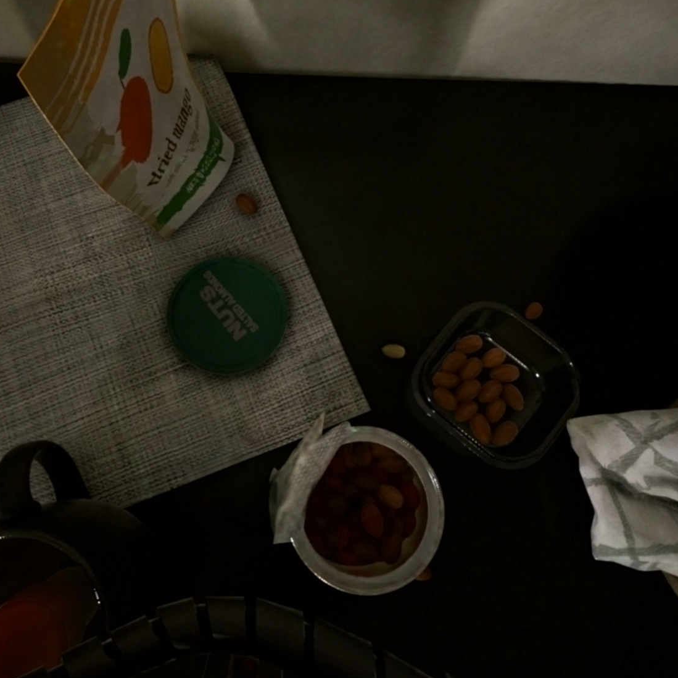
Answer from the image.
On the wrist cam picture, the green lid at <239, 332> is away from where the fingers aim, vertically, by 13.0 centimeters up.
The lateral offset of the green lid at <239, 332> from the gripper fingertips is 2.2 centimeters left.
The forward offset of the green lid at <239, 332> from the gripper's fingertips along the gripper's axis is 17.5 centimeters.
